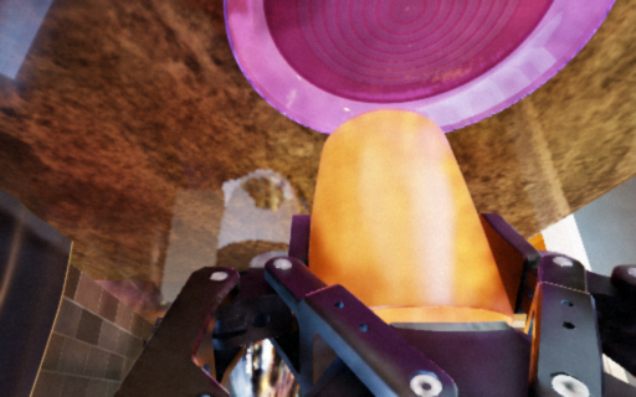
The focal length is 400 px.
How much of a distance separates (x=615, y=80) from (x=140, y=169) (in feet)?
1.22

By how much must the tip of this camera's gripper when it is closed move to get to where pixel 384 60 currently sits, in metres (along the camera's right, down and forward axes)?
(0.010, -0.097, 0.069)

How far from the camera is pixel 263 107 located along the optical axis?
0.28 meters

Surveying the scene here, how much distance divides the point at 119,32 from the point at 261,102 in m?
0.09

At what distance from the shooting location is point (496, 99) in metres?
0.26

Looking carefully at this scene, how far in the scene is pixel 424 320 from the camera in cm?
18.1

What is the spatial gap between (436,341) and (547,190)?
376 millimetres

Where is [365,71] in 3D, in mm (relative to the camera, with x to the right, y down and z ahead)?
(30, -80, 249)

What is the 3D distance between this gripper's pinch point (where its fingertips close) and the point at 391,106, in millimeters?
134

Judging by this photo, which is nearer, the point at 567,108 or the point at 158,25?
the point at 158,25

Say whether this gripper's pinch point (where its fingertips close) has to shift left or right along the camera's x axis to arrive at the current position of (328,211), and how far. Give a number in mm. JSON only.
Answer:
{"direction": "left", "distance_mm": 27}

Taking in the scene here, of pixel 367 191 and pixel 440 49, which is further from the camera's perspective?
pixel 440 49

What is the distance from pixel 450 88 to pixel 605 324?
0.19 meters

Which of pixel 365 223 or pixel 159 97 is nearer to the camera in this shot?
pixel 365 223

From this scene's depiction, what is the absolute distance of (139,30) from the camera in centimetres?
22.3

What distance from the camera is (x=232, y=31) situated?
20.2cm

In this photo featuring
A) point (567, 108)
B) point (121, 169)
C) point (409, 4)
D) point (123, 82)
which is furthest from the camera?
point (121, 169)

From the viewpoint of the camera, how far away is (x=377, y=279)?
0.394ft

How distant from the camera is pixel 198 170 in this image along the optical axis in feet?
1.18

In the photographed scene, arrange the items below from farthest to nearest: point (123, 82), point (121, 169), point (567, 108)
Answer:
point (121, 169) → point (567, 108) → point (123, 82)

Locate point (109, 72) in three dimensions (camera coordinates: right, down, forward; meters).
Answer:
(-0.131, -0.079, 0.251)

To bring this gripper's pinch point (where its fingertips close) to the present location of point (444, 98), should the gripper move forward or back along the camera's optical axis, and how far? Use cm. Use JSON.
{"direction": "forward", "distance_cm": 9.9}

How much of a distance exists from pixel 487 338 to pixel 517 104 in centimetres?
23.9

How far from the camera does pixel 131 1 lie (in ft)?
0.68

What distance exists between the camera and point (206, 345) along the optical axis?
0.303ft

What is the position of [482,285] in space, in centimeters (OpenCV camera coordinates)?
(5.0, 2.7, 12.2)

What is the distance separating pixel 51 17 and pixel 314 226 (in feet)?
0.62
